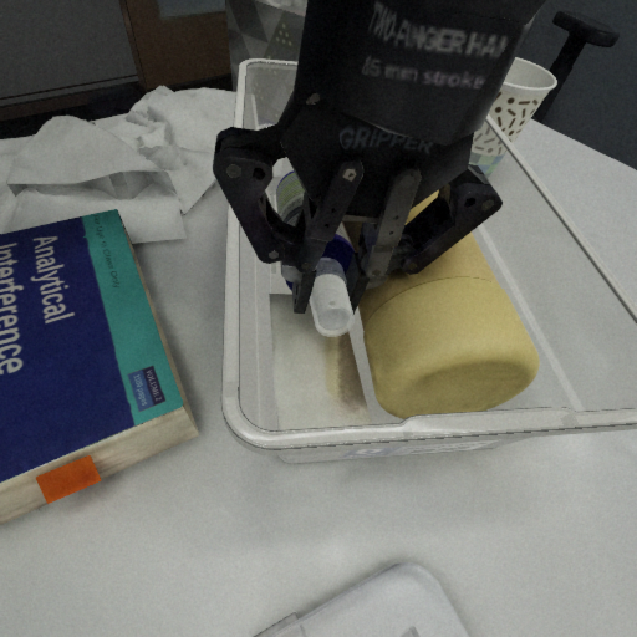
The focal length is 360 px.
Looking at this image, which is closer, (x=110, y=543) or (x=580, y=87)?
(x=110, y=543)

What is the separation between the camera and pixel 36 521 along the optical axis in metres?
0.196

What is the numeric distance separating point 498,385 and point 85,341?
0.241m

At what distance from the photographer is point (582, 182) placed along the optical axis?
478 mm

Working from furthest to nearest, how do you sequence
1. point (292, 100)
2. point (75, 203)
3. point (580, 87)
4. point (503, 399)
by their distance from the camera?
point (580, 87), point (75, 203), point (503, 399), point (292, 100)

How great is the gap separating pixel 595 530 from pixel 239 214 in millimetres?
278

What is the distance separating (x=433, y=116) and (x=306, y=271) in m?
0.100

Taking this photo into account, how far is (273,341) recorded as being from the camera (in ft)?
0.870

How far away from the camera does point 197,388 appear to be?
0.250 m

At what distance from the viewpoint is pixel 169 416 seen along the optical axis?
19.7cm

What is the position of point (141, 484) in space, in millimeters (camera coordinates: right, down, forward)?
(-103, 97, 212)

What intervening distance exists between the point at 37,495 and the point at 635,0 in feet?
5.859

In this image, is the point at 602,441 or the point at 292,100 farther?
the point at 602,441

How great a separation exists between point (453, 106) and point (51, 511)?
0.268m

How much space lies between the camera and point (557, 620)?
0.195 m

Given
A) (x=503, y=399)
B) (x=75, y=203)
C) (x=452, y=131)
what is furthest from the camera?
(x=75, y=203)

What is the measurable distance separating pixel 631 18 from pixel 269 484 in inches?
66.94

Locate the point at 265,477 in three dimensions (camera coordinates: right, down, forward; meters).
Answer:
(-0.032, 0.096, 0.221)

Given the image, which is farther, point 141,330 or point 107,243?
point 107,243

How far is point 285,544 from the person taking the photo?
20.2 centimetres

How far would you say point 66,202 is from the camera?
1.068 feet

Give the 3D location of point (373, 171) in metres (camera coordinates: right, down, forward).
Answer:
(0.024, -0.063, 0.155)

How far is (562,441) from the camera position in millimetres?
257
